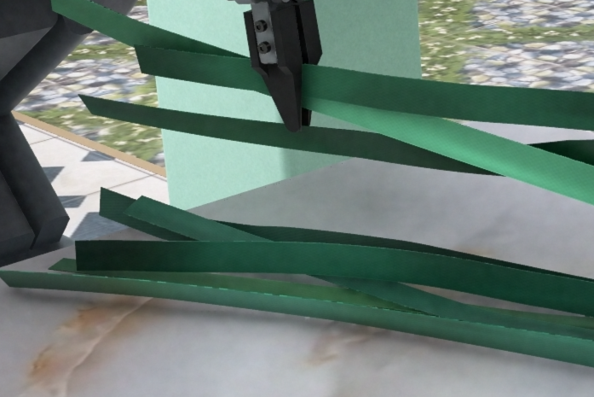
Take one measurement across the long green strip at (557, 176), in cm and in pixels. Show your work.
Real size: about 1.6 cm
Edges: (552, 192), (564, 156)
Apparent size = sqrt((564 - 552)^2 + (192 - 156)^2) = 38 px
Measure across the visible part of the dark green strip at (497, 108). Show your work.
Real size: about 1.6 cm
Edges: (496, 122), (500, 86)
Apparent size = sqrt((500 - 496)^2 + (122 - 86)^2) = 36 px
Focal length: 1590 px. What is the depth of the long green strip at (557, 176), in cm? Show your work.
Distance = focal length * real size / apparent size = 1590 * 1.6 / 38 = 66.9 cm
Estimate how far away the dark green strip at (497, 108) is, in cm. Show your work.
Distance = focal length * real size / apparent size = 1590 * 1.6 / 36 = 70.7 cm
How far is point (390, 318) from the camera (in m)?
0.72
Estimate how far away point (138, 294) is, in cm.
77.8
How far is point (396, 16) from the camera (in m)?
1.83
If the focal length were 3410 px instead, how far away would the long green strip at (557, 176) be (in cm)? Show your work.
Distance = focal length * real size / apparent size = 3410 * 1.6 / 38 = 143.6 cm
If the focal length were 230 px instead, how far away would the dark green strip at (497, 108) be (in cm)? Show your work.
Distance = focal length * real size / apparent size = 230 * 1.6 / 36 = 10.2 cm
